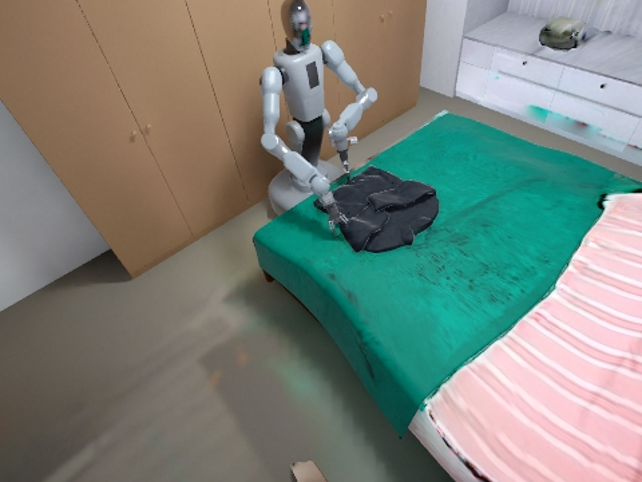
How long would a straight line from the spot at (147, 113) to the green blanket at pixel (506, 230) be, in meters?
2.04
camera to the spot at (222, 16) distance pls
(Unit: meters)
2.21
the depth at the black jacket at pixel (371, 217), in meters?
2.13
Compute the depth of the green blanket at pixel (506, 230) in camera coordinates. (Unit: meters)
2.05
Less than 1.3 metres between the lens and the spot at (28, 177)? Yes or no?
No
